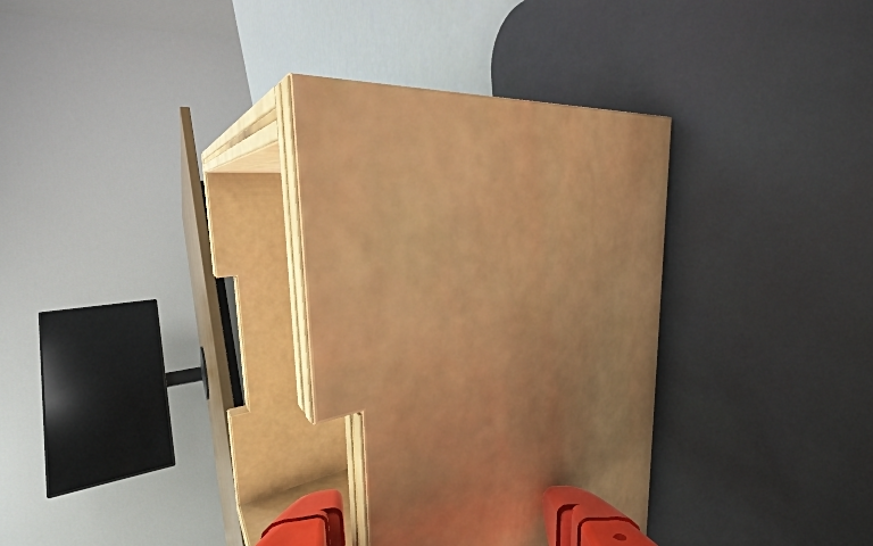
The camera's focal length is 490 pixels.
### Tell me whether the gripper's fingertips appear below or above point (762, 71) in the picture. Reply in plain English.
The gripper's fingertips appear below point (762, 71) in the picture.

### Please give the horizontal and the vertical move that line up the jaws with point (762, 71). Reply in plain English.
Adjust 4.5 centimetres right and 6.8 centimetres up.

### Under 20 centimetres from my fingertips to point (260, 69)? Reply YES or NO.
NO

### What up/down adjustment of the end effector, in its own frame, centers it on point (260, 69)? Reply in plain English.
You'd move 13.1 centimetres up.

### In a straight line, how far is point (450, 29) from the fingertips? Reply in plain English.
Looks like 13.3 centimetres.

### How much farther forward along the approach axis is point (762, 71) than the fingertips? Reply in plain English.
0.8 centimetres.

